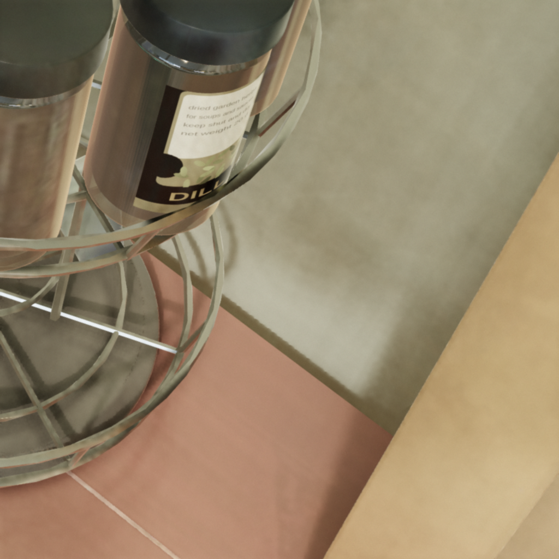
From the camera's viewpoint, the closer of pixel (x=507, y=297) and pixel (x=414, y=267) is pixel (x=507, y=297).
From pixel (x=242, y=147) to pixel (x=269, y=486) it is 12.3 cm.
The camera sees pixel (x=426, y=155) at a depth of 55.0 cm.
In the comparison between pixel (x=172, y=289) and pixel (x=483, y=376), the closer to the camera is pixel (x=483, y=376).
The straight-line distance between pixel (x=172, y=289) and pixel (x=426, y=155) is 14.6 cm.
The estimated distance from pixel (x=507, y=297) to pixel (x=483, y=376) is 3.0 cm.
